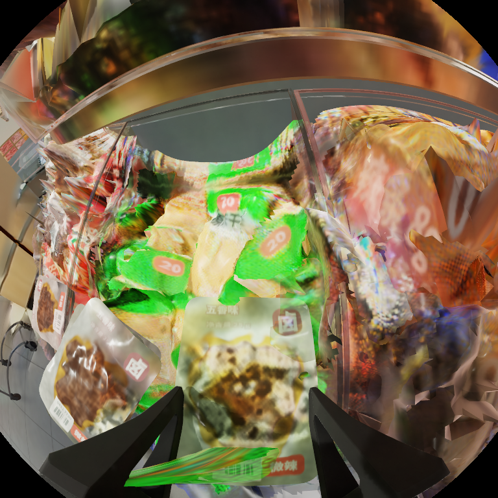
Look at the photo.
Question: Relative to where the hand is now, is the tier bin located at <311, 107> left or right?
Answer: Right.

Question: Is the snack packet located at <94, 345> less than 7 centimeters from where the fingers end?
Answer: nope

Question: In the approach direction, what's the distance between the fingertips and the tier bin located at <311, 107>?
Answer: About 6.3 centimeters along the axis.

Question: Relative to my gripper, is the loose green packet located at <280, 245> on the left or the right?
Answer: I'm going with right.

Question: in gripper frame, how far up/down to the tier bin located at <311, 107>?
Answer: Move the gripper 16.3 centimeters up.

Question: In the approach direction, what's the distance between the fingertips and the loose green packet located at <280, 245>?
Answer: Approximately 5.5 centimeters.

